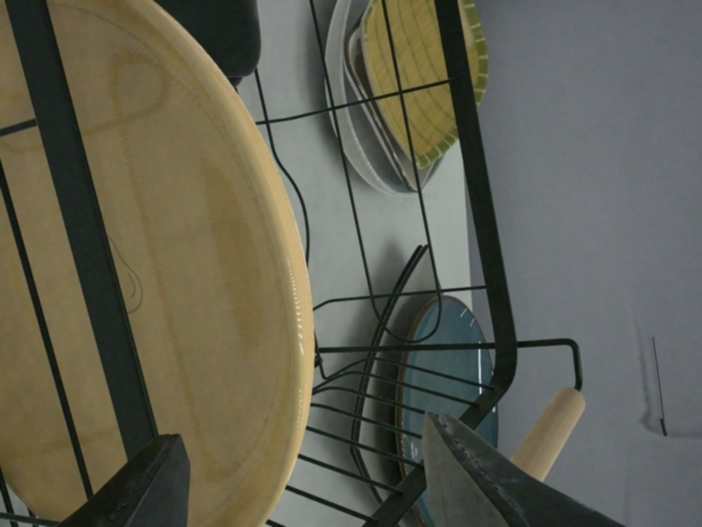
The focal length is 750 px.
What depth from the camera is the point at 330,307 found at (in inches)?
23.45

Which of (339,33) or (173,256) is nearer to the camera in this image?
(173,256)

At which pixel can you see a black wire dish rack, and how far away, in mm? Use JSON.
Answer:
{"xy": [545, 439], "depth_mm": 393}

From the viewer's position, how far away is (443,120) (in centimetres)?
71.2

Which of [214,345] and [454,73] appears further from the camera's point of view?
[454,73]

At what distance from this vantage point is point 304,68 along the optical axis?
59.6cm

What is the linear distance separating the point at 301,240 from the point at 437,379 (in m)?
0.202

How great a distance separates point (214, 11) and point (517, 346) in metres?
0.276

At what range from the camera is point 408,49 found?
0.693 meters

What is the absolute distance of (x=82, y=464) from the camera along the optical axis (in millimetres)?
251

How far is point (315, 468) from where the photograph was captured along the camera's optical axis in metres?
0.559

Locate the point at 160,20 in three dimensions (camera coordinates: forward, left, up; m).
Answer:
(0.182, 0.046, 0.059)

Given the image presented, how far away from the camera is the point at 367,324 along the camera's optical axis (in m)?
0.643

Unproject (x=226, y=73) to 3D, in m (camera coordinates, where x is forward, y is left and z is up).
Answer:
(0.427, 0.071, 0.108)

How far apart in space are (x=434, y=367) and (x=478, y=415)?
24.6cm

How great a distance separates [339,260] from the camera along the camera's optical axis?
24.15 inches

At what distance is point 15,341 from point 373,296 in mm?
271

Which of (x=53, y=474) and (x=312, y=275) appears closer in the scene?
(x=53, y=474)
